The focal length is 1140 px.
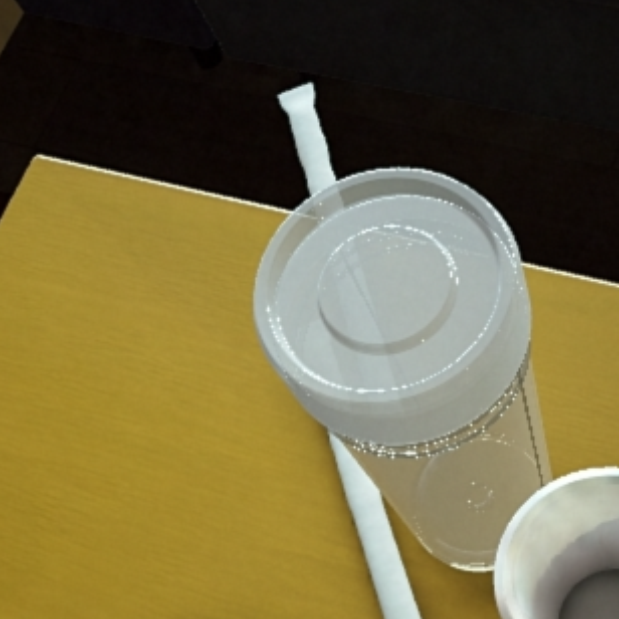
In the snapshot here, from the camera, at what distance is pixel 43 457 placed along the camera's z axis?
55.8cm

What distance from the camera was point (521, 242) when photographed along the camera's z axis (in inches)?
54.36

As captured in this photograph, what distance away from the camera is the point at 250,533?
1.671 ft

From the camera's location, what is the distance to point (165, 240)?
59.6 centimetres

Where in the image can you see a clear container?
(408,380)

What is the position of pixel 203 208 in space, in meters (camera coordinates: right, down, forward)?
(-0.053, -0.051, 0.599)

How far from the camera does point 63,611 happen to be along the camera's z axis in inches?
20.39

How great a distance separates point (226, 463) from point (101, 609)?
0.086 m

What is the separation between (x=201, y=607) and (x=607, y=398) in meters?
0.202

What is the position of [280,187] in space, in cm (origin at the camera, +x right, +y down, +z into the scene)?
(-3.6, -15.7, 151.5)

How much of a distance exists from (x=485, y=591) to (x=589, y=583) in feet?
0.148

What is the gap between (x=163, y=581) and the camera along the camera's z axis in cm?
51.1

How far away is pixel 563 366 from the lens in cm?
50.3

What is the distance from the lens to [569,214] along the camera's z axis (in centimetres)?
138.0
